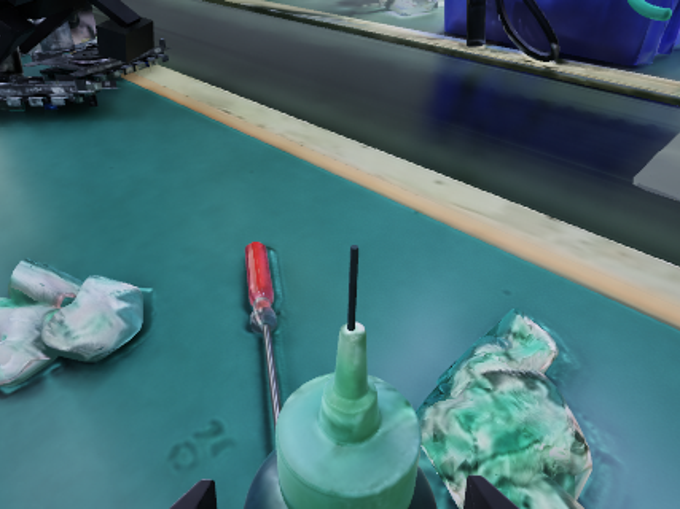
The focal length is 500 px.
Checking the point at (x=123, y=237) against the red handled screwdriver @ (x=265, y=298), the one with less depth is the red handled screwdriver @ (x=265, y=298).
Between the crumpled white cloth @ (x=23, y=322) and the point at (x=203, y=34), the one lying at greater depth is the point at (x=203, y=34).
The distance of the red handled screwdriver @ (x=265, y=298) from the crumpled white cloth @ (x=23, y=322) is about 0.09 m.
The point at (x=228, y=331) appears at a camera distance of 0.21 m.
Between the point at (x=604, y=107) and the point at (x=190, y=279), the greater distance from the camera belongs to the point at (x=604, y=107).
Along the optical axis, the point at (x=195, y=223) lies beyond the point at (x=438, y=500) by 0.13 m.
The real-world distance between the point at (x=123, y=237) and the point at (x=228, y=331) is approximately 0.10 m.
